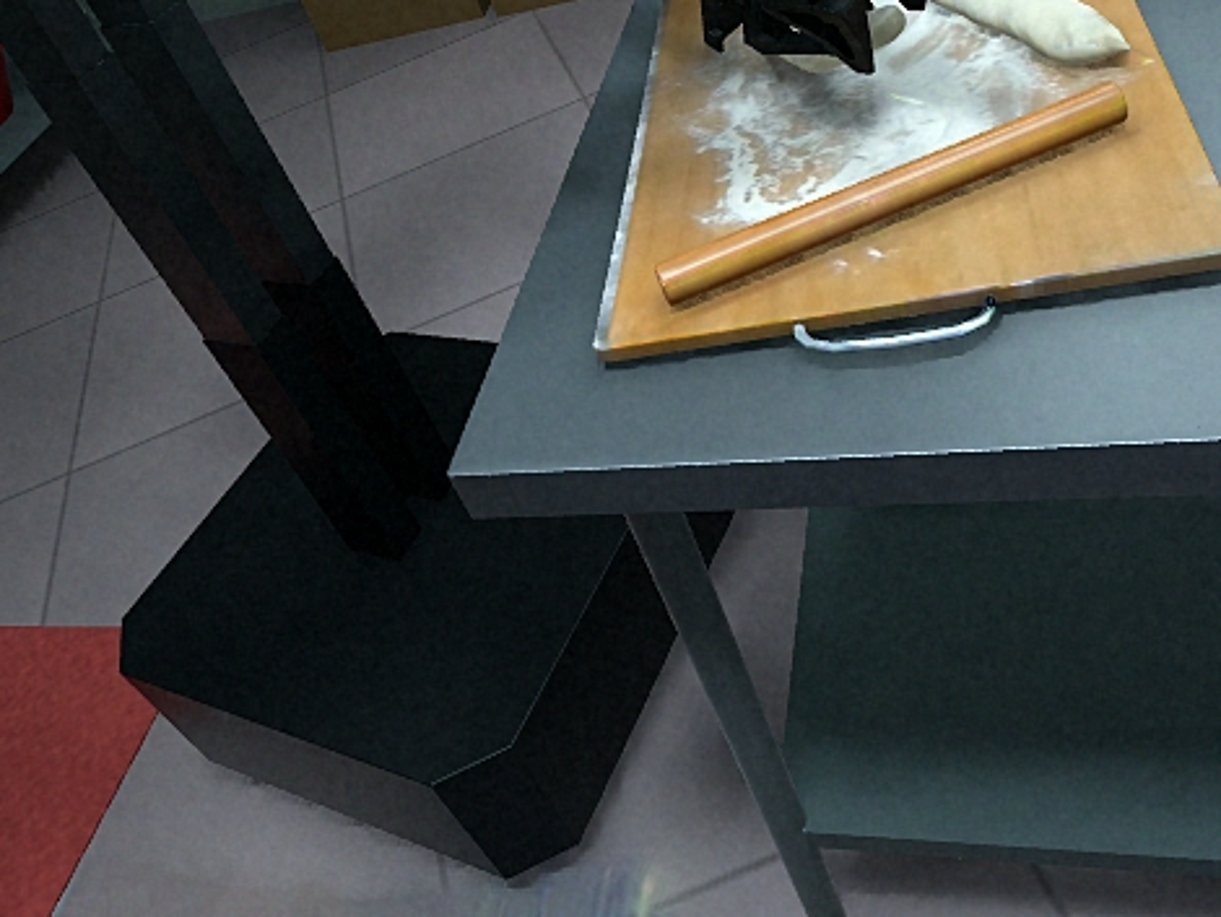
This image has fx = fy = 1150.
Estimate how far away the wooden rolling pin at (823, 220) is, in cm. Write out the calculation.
Actual size ~ 28.4 cm
Edges: (659, 287), (1124, 98)
Size in pixels = sqrt((1124 - 659)**2 + (287 - 98)**2) = 502 px
Distance from the camera = focal length * actual size / size in pixels = 1150 * 28.4 / 502 = 65.1 cm
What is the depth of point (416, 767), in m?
1.147
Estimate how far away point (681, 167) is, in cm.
78.5
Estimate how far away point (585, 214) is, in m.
0.807
